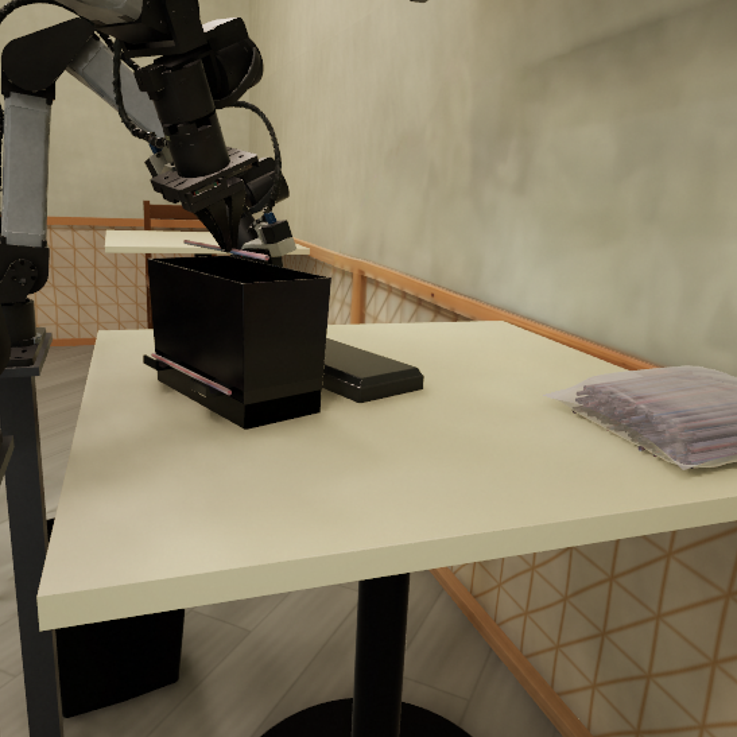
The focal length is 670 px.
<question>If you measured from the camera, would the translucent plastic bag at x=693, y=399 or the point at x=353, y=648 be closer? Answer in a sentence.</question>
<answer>The translucent plastic bag at x=693, y=399 is nearer the lens.</answer>
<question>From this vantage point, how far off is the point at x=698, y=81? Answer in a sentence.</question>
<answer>It's about 940 mm away.</answer>
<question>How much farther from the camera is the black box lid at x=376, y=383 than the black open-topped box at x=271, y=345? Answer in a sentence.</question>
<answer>That's about 126 mm.</answer>
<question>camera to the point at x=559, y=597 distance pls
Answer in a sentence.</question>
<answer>It's about 1325 mm away.</answer>
